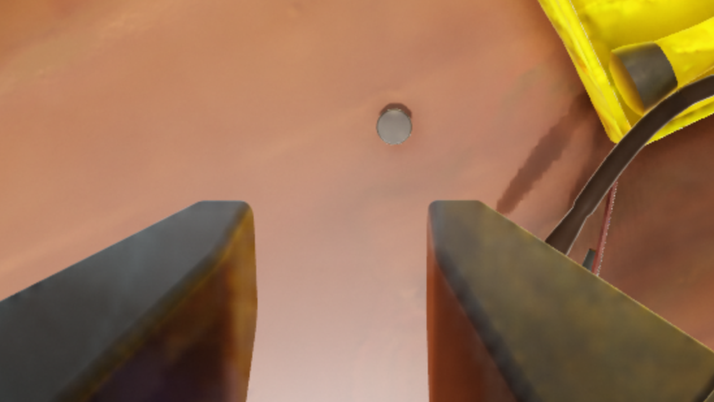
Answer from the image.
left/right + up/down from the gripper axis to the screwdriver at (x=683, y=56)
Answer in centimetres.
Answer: It's 5.7 centimetres right and 1.5 centimetres down in the gripper's frame.
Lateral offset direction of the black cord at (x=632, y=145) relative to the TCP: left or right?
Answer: right
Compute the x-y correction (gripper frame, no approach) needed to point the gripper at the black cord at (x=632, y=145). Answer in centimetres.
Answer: To line the gripper up with the black cord at (x=632, y=145) in its own frame, it should move 4.5 centimetres right and 2.6 centimetres down.
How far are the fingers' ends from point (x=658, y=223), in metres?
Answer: 0.134 metres from the fingertips.
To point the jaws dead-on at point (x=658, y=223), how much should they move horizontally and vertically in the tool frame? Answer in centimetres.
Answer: The sideways and vertical offset from the gripper's axis to point (x=658, y=223) is 5.5 centimetres right and 4.9 centimetres down.
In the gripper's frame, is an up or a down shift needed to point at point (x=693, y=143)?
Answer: In the gripper's frame, pointing straight at point (x=693, y=143) requires the gripper to move down.
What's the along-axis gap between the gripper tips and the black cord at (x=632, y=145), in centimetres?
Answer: Roughly 9.4 centimetres ahead of the tips.
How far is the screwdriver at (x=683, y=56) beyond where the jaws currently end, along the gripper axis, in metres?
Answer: The screwdriver at (x=683, y=56): 0.108 metres.
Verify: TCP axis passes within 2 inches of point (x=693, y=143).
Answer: no
